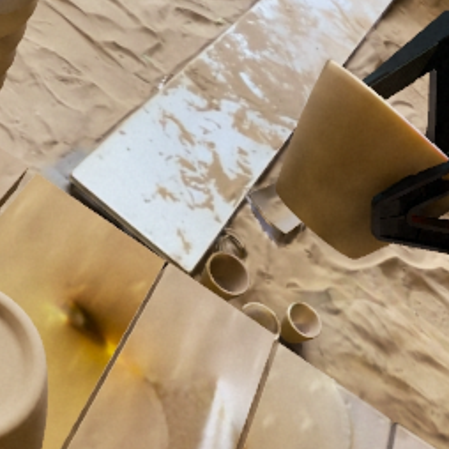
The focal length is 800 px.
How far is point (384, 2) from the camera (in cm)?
181.9
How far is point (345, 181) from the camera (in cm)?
25.7
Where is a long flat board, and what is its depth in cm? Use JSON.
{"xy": [170, 182], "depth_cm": 112.0}
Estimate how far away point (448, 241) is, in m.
0.26
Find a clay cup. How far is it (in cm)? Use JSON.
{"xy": [350, 135], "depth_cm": 25.4}
